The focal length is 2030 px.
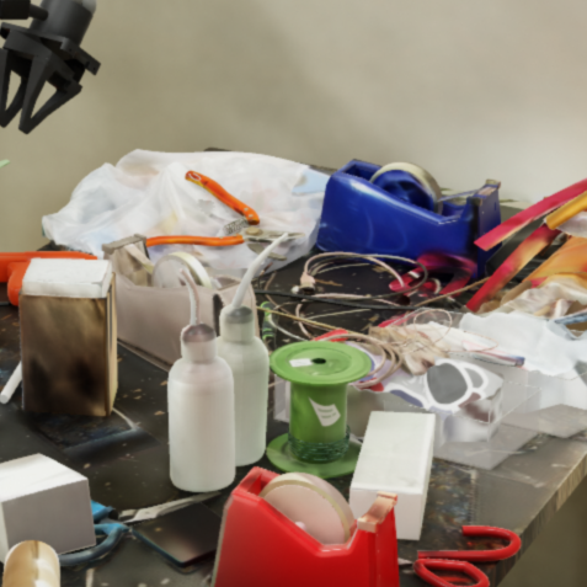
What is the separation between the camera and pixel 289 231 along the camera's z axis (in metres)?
2.409

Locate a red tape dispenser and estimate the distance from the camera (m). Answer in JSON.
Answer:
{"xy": [277, 550], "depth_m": 1.675}

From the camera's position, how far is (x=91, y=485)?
6.202 feet

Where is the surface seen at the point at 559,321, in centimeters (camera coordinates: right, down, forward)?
(27.1, 2.9, 209.1)

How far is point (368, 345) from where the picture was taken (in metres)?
2.047

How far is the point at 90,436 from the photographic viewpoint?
1984mm

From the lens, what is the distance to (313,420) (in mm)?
1911

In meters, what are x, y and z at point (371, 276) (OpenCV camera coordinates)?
(0.090, -0.020, 2.377)

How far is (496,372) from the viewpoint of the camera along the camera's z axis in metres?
1.998

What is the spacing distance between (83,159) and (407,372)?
1.025 metres

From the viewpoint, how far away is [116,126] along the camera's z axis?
287.7cm

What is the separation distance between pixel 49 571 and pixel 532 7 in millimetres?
1157

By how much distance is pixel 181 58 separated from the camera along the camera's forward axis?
2.789 m
